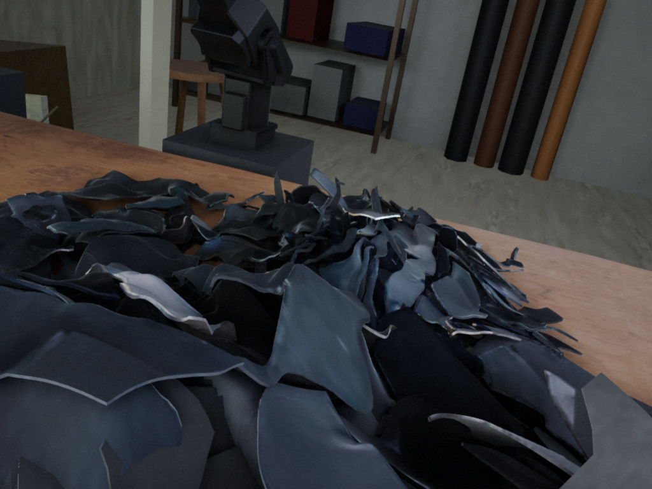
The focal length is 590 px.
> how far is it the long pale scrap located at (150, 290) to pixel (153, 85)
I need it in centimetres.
Straight-line distance, the long pale scrap located at (150, 290) to pixel (153, 85): 169.1 cm.
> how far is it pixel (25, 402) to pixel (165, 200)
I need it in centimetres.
Straight-line distance, pixel (25, 402) to pixel (165, 200): 30.4 cm.
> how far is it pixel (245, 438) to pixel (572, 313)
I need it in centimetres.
Straight-line distance, pixel (245, 438) to pixel (572, 313): 32.0 cm.
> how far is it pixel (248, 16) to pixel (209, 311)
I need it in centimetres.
Straight-line distance, pixel (248, 16) to pixel (209, 311): 44.7 cm.
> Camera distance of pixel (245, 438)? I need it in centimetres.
From the viewpoint of this photo, pixel (245, 438) is 20.3 cm away.
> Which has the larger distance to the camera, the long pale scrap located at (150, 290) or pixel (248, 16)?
Depth comparison of the long pale scrap located at (150, 290) and pixel (248, 16): the farther is pixel (248, 16).
